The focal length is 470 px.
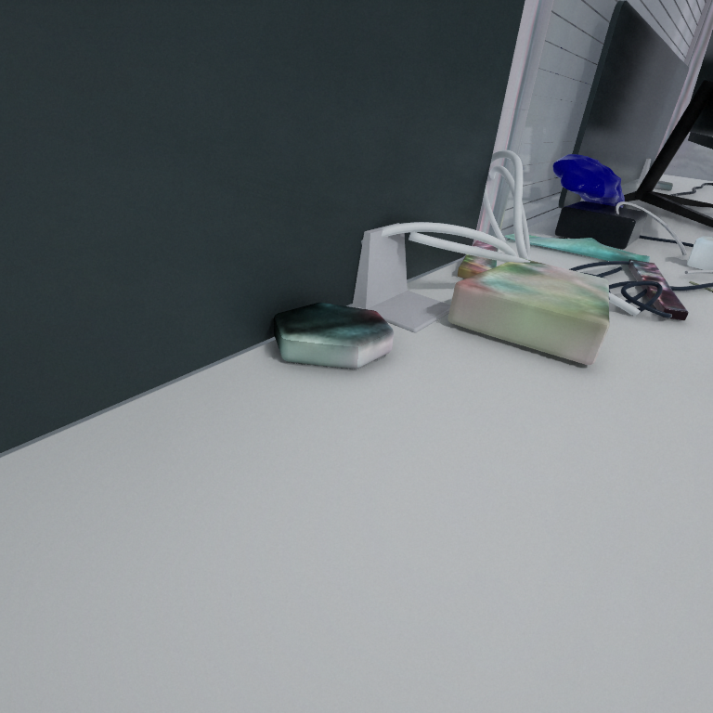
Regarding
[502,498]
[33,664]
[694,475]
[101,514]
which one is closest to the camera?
[33,664]

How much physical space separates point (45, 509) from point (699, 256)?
0.58 metres

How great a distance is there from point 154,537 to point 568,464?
0.526 ft

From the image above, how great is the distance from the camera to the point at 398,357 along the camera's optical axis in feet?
0.87

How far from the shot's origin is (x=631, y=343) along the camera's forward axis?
30.7 centimetres

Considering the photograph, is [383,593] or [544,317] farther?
[544,317]

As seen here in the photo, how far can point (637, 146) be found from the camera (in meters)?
0.96

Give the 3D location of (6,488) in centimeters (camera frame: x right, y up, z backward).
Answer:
(-12.0, -4.5, -16.0)

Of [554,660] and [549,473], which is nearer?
[554,660]

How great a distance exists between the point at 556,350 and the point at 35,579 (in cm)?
26.1

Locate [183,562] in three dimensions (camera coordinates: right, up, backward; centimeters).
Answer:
(-5.2, -6.2, -14.1)

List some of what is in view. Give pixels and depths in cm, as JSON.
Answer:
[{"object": "green wrapper", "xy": [587, 243], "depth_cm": 48.8}, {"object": "mottled rectangular box", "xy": [553, 326], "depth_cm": 27.0}, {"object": "black computer monitor", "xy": [703, 136], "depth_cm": 83.4}]

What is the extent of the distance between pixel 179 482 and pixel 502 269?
25.5cm

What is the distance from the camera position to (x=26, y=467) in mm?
169

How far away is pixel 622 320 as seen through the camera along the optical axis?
1.121ft

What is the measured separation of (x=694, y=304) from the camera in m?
0.39

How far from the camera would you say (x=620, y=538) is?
6.42 inches

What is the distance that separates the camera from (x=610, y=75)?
62.2 cm
